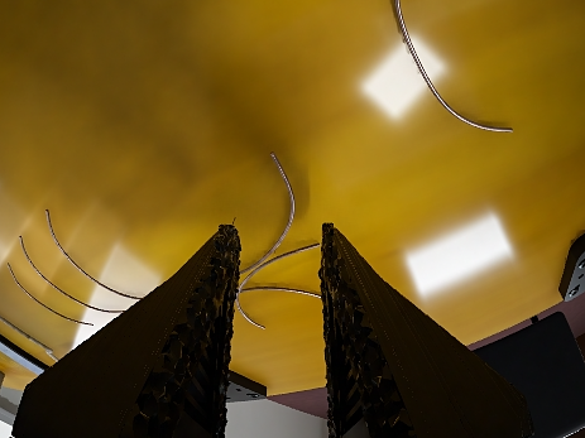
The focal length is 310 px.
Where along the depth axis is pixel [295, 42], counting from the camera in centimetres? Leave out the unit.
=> 7.5
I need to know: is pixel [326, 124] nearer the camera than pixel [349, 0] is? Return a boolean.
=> false
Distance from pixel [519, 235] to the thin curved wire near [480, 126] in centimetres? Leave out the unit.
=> 7.5
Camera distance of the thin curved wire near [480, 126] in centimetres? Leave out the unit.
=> 8.8
